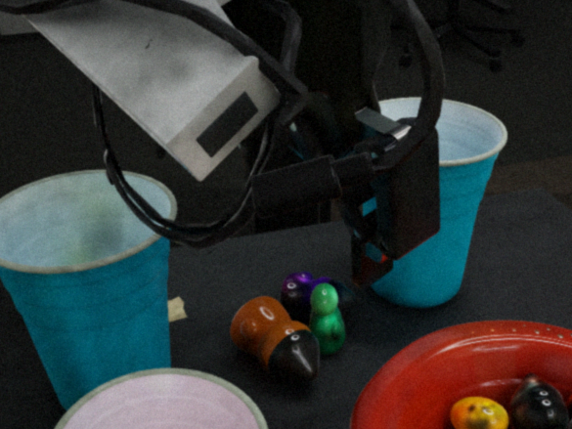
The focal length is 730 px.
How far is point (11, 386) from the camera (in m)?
0.422
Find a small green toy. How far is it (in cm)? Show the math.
Location: (321, 299)
Endpoints: (317, 285), (332, 352)
Size in pixels = sqrt((332 - 317)^2 + (352 - 285)^2) = 69 px
Physical size: about 4.1 cm
Depth = focal length * physical size / size in pixels = 730 * 4.1 / 69 = 43.4 cm
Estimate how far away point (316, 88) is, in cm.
28.5
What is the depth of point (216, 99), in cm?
20.1
